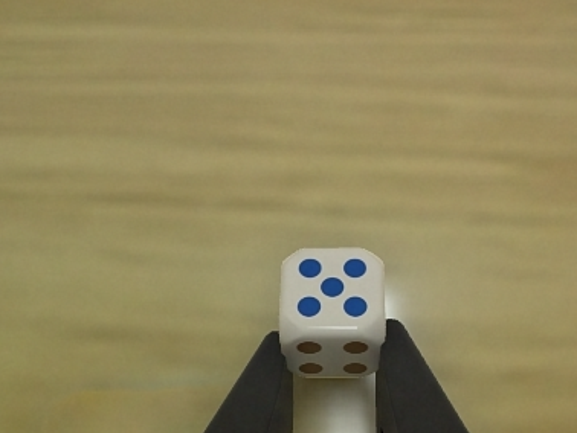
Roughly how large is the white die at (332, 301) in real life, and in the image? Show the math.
Physical span ≈ 1.8 cm
Endpoints: (332, 248), (332, 378)
Span in the image = 378 − 248 = 130 px
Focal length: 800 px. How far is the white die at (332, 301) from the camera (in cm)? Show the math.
Depth = focal length × physical span / span in the image = 800 × 1.8 / 130 = 11.1 cm
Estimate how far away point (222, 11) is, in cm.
16.6
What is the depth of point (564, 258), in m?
0.15
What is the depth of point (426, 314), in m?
0.14
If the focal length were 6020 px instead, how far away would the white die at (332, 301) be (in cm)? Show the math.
Depth = focal length × physical span / span in the image = 6020 × 1.8 / 130 = 83.4 cm
